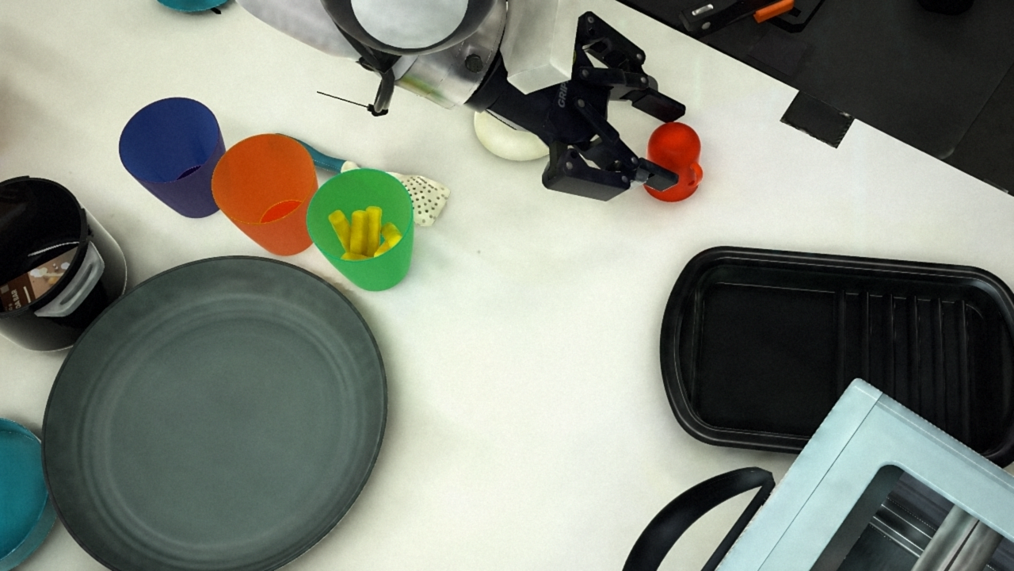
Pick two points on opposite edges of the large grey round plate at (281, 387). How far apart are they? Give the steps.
Physical size: about 24.8 cm
Opposite edges: (44, 413), (387, 413)
Size in pixels = 387 - 44 = 343 px
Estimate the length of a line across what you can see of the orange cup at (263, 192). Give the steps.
Physical size: about 8.4 cm
Opposite edges: (259, 245), (269, 133)
Size in pixels = sqrt((269 - 259)^2 + (245 - 133)^2) = 112 px
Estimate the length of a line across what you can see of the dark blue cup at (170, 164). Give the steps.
Physical size: about 8.3 cm
Opposite edges: (166, 204), (178, 96)
Size in pixels = sqrt((178 - 166)^2 + (204 - 96)^2) = 109 px
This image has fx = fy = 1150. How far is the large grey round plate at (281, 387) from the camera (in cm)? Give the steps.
Distance = focal length * physical size / size in pixels = 1150 * 24.8 / 343 = 83.1 cm
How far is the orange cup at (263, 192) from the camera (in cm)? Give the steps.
Distance = focal length * physical size / size in pixels = 1150 * 8.4 / 112 = 86.2 cm
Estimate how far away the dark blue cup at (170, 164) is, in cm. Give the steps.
Distance = focal length * physical size / size in pixels = 1150 * 8.3 / 109 = 87.6 cm
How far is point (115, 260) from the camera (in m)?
0.868
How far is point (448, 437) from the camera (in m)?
0.830
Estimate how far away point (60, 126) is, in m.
0.978
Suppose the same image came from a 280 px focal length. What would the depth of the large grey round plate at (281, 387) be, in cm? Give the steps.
Distance = focal length * physical size / size in pixels = 280 * 24.8 / 343 = 20.2 cm
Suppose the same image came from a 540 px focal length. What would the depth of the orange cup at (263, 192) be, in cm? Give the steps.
Distance = focal length * physical size / size in pixels = 540 * 8.4 / 112 = 40.5 cm
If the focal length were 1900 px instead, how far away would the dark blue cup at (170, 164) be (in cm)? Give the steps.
Distance = focal length * physical size / size in pixels = 1900 * 8.3 / 109 = 144.7 cm
